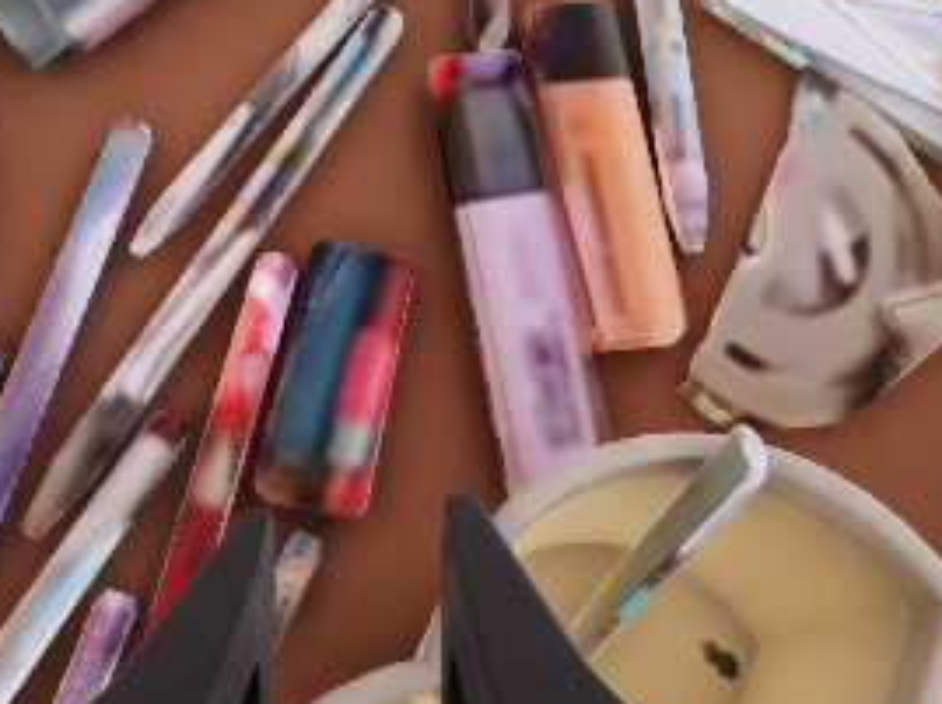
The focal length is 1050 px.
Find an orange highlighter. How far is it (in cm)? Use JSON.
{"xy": [611, 257], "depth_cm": 24.9}
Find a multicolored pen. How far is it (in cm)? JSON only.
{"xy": [292, 152], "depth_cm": 26.3}
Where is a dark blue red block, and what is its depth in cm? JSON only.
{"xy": [344, 422], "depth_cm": 23.1}
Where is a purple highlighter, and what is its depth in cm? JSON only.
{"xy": [485, 96], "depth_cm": 26.8}
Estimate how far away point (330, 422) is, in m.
0.231
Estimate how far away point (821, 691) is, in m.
0.178
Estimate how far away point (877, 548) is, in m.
0.156
